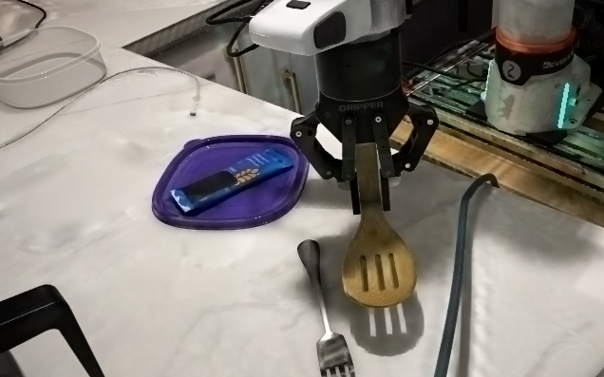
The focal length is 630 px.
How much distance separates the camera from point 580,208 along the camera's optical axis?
0.906 m

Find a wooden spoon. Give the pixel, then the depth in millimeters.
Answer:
(366, 248), 559 millimeters

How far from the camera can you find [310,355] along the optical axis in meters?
0.528

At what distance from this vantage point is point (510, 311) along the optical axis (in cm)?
53.4

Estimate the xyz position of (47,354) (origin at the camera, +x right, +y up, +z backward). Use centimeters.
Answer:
(-21.8, -14.4, -57.1)

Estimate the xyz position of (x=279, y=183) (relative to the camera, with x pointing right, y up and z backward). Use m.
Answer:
(-0.025, 0.005, -0.721)

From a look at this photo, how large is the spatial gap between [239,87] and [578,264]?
2.959 feet

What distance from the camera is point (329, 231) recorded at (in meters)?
0.650

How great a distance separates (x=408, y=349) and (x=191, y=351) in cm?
18.5

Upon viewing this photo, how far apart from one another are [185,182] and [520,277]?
0.392 metres

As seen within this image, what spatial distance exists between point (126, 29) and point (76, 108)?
0.924ft

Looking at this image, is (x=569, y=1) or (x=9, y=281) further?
(x=569, y=1)

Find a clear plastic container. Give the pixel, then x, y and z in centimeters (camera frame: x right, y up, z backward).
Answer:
[76, 53], at (-37.3, 22.5, -108.4)

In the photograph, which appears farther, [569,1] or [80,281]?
[569,1]

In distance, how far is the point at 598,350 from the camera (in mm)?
489

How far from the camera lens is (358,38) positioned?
49.6cm

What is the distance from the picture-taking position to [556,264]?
56.9 centimetres

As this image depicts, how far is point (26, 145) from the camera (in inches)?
34.16

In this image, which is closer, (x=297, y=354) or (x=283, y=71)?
(x=297, y=354)
